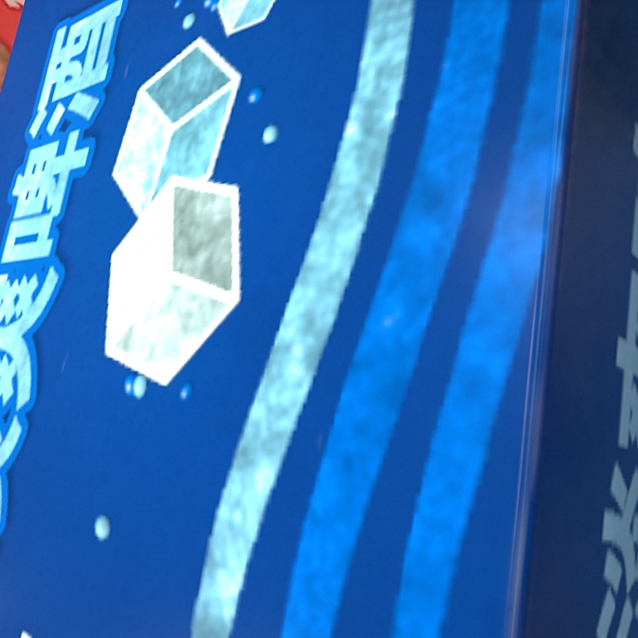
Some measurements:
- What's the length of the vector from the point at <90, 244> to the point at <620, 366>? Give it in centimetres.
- 16.9 cm
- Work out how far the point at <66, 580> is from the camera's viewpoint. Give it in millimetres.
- 200 mm
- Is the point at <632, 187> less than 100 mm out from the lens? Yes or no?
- no
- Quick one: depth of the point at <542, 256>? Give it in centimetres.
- 12.8 cm
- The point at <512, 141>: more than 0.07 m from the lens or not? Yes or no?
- yes
